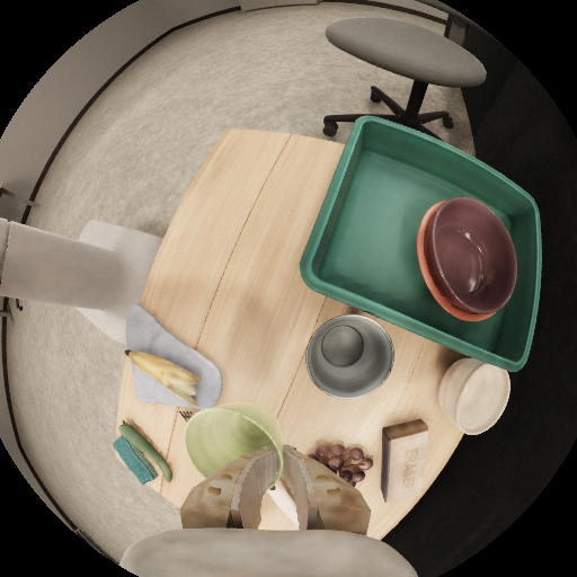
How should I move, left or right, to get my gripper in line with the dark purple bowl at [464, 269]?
Confirmed: right.
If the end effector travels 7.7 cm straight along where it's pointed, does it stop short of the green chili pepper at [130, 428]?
yep
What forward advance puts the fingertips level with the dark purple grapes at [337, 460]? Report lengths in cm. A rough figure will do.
About 9 cm, forward only.
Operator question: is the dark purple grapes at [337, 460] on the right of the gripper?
yep
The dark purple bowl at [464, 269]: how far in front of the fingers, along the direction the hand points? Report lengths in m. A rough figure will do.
I'd say 0.08 m.
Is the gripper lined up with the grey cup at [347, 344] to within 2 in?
nope
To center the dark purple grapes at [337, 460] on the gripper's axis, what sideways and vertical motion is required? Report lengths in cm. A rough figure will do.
It's 7 cm right and 9 cm down in the gripper's frame.
